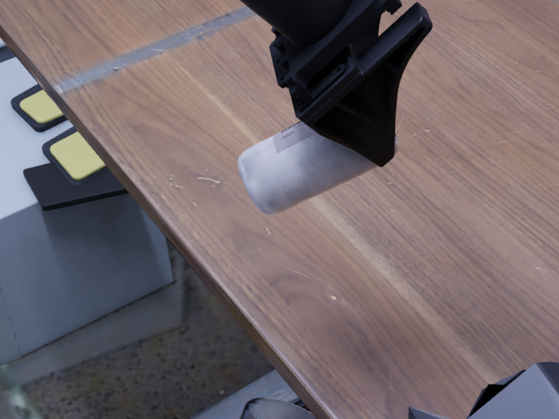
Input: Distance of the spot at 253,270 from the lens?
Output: The spot at 253,270 has a depth from the camera of 105.7 cm.
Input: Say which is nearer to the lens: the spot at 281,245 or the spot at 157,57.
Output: Weighing the spot at 281,245 against the spot at 157,57 for camera distance, the nearer is the spot at 281,245.
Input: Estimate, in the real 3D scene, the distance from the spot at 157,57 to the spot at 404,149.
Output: Measured in 3D, the distance from the spot at 157,57 to the spot at 404,149 is 27.0 cm.
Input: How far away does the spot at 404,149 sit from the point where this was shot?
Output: The spot at 404,149 appears at a camera distance of 114.8 cm.
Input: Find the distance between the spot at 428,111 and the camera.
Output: The z-distance from the camera to the spot at 428,111 is 118.2 cm.
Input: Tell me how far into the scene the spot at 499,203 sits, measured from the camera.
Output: The spot at 499,203 appears at a camera distance of 109.2 cm.
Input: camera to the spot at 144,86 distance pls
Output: The distance between the camera and the spot at 144,86 comes out to 123.5 cm.
